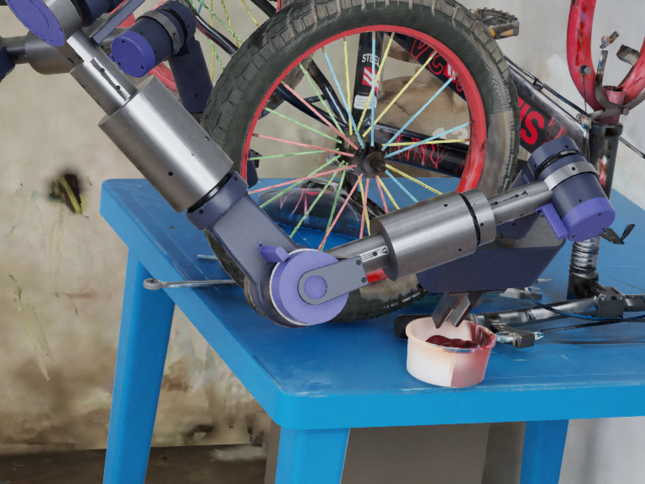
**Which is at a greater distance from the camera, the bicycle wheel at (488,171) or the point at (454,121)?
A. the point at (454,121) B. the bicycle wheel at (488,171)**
A

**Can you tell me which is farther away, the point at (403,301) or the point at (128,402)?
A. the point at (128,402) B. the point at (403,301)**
A

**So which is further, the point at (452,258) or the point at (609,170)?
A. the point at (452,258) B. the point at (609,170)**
B

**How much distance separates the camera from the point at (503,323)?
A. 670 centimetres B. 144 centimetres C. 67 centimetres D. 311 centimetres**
D

